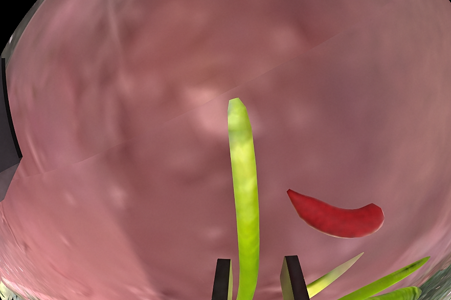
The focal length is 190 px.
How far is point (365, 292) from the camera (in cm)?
12.1
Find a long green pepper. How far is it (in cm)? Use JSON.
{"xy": [237, 112], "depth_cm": 6.8}
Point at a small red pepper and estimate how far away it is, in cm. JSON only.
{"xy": [370, 224], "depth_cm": 8.2}
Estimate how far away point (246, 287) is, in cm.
10.3
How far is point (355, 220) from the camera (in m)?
0.08
